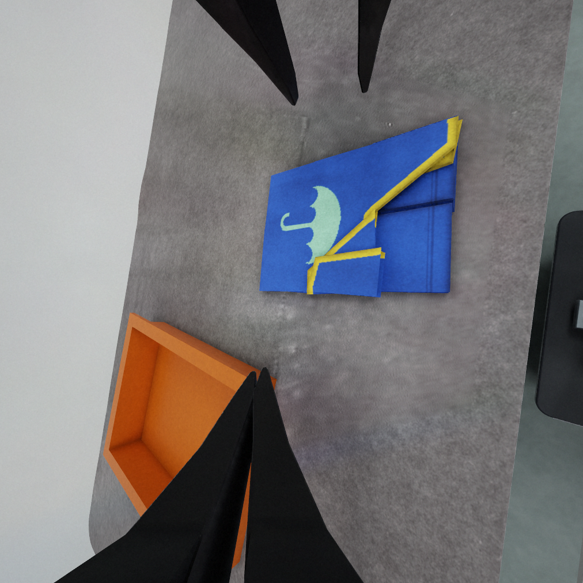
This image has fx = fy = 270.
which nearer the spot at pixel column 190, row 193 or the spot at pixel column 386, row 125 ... the spot at pixel column 386, row 125
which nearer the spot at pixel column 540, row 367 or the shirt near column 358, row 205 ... the shirt near column 358, row 205
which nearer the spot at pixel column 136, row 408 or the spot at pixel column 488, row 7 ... the spot at pixel column 488, row 7
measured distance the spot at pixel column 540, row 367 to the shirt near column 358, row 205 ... 68.5 cm
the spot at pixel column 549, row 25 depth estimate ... 21.9 cm
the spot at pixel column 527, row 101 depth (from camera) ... 22.2 cm
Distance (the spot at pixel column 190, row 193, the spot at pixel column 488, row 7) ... 49.0 cm
